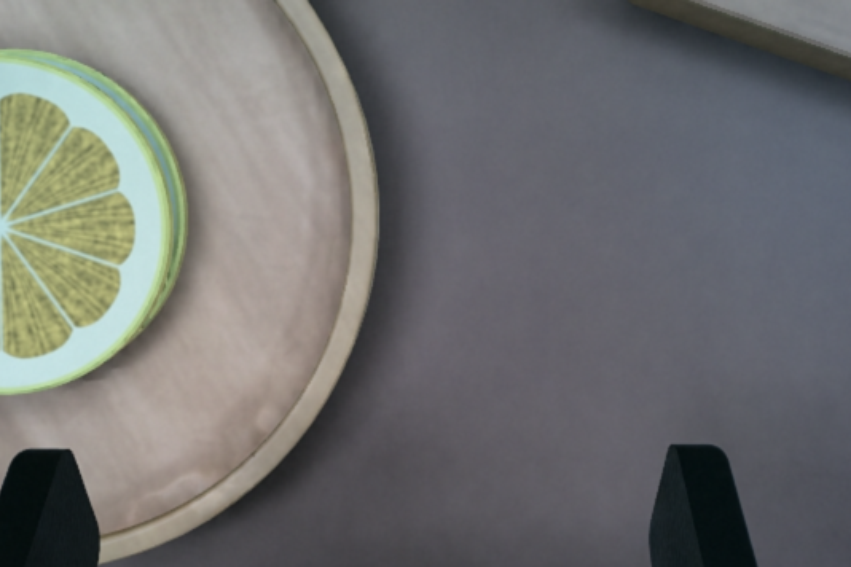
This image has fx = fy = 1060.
- Should the TCP slide left or right to align with the spot at pixel (x=249, y=297)?
- Going by the photo, left.
- how far sideways is the spot at pixel (x=131, y=175) from the tool tip
- I'd say 4.3 centimetres to the left.
- The spot at pixel (x=641, y=121), left or right of the fingertips, and how much?
- Around 4.8 centimetres to the right.
- if the hand moves 9 centimetres straight ahead, does it still fall short of the spot at pixel (x=249, y=297)
Yes or no?
- No
